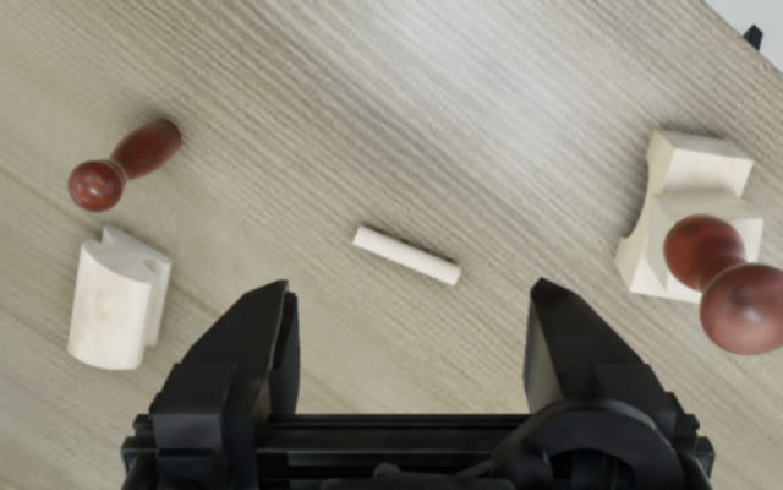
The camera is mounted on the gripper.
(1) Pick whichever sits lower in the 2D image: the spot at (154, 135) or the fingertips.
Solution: The fingertips
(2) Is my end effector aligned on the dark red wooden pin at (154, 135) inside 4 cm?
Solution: No
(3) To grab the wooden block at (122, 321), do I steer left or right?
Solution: left
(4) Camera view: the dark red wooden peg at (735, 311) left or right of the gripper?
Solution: right
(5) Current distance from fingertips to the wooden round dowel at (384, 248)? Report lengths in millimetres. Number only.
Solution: 147
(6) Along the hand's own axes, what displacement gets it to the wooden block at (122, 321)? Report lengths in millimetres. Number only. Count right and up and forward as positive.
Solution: [-119, -74, 125]
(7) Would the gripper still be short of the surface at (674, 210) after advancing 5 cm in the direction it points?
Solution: Yes
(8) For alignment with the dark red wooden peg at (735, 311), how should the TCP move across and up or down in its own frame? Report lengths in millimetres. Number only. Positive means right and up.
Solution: [90, -14]
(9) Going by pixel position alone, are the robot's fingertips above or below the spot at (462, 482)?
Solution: Above
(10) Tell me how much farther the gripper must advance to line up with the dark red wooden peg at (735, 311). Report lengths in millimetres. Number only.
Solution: 29
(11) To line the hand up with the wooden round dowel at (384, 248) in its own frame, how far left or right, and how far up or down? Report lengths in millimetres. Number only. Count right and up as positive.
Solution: [-7, -46]
